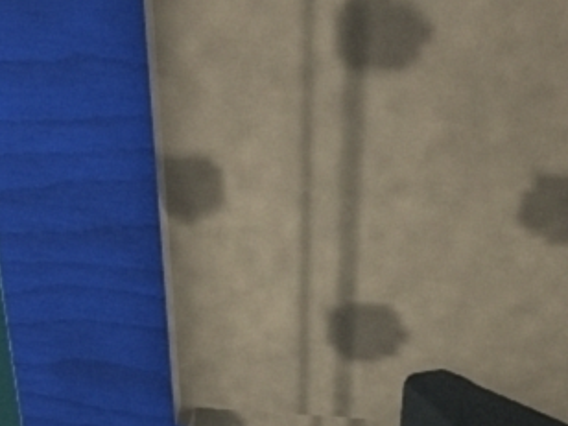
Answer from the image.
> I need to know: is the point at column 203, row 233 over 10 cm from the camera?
yes
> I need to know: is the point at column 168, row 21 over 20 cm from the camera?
no
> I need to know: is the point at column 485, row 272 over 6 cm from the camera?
yes
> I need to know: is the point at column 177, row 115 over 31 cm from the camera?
no
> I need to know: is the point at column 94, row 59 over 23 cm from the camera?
no
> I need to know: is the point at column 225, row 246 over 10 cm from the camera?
yes
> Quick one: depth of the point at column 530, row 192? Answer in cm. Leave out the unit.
13.6
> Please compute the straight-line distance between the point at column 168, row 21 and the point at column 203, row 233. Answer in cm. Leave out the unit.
2.4
